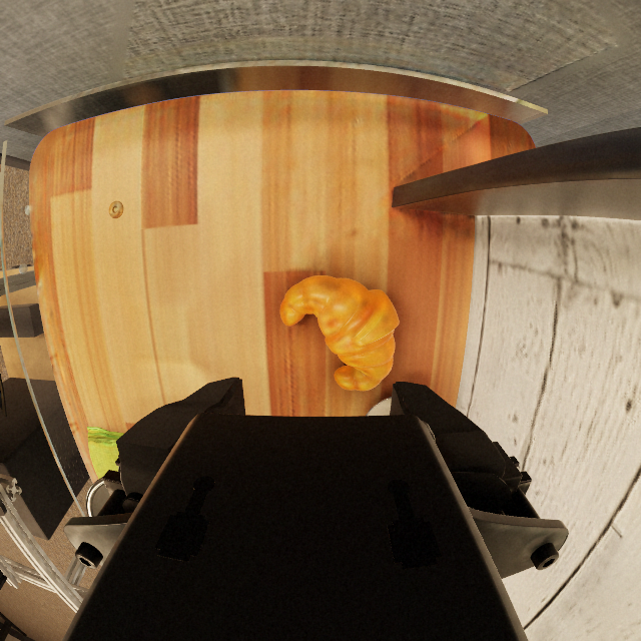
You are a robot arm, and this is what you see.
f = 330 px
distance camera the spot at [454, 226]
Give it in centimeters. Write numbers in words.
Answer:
fifteen centimetres
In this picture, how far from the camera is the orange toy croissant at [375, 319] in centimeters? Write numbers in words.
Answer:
thirteen centimetres
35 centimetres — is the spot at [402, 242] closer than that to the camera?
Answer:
yes
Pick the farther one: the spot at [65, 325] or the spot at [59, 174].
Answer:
the spot at [65, 325]
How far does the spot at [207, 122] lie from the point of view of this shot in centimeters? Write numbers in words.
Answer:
thirteen centimetres
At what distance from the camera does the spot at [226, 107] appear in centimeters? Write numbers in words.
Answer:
thirteen centimetres
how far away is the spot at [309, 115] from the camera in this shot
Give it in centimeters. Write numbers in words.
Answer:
thirteen centimetres
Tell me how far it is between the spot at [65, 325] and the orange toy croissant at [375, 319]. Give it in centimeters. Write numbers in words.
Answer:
sixteen centimetres
